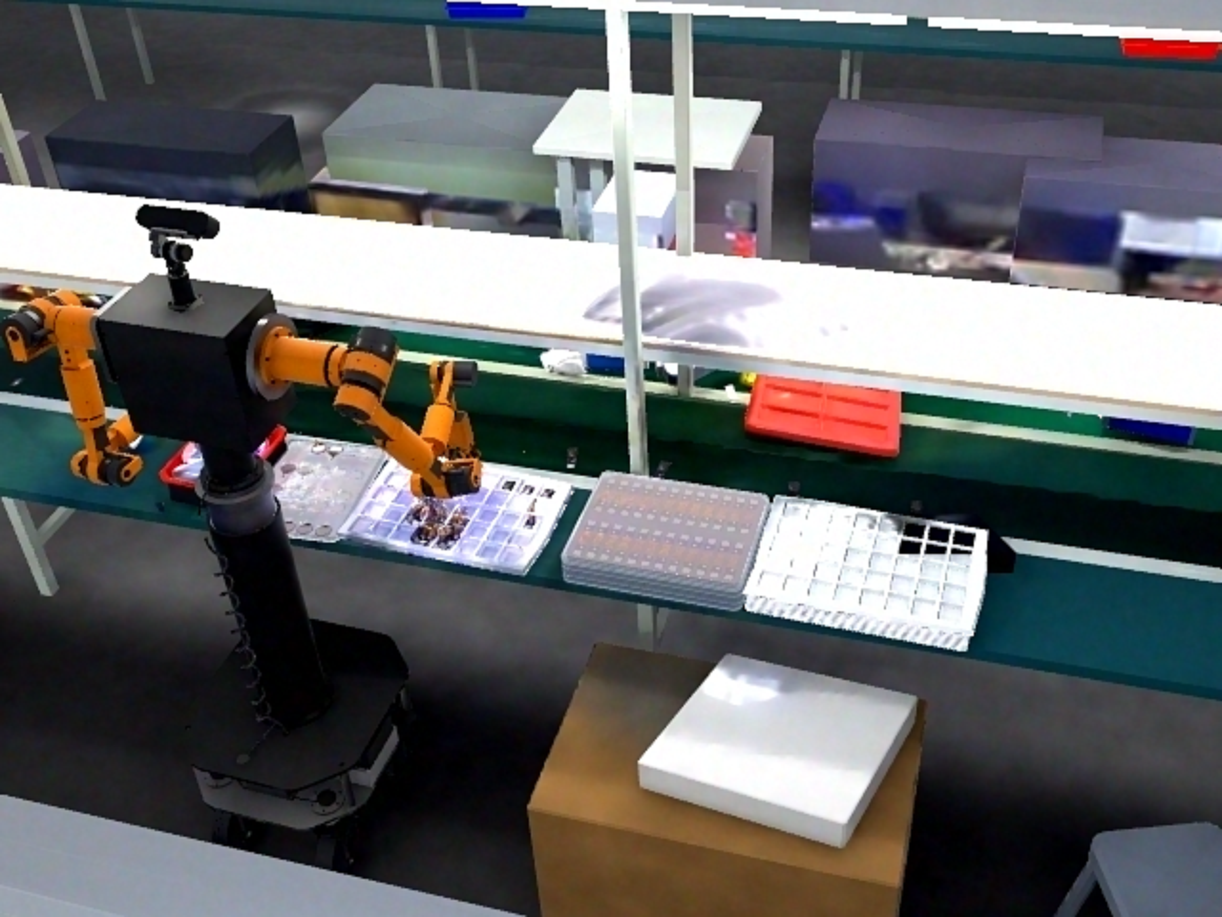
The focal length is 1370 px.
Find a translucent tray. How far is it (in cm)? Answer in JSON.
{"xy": [610, 518], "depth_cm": 309.7}
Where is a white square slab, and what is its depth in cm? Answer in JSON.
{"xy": [753, 742], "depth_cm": 284.5}
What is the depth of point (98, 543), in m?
4.417
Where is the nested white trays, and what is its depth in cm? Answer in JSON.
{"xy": [850, 591], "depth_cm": 291.2}
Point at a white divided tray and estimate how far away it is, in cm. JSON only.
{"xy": [489, 516], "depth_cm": 324.7}
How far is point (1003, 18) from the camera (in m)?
2.275
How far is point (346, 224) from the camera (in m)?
3.564
